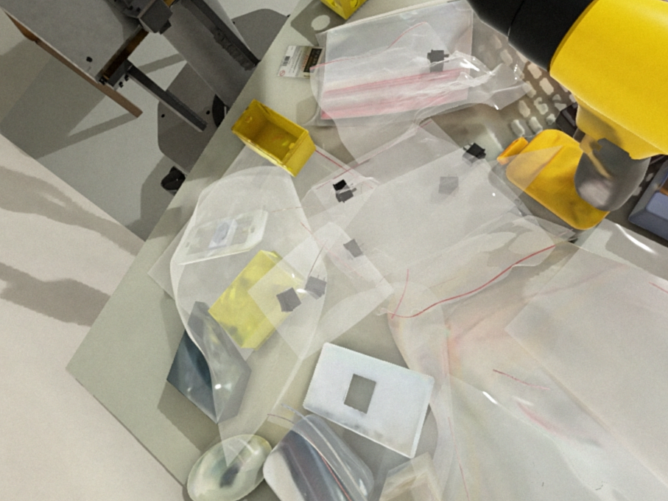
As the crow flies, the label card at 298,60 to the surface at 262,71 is 2.0 in.
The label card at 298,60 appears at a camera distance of 18.6 in.
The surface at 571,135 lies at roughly 14.5 in from the camera.
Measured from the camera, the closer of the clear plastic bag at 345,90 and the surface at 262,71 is the clear plastic bag at 345,90.
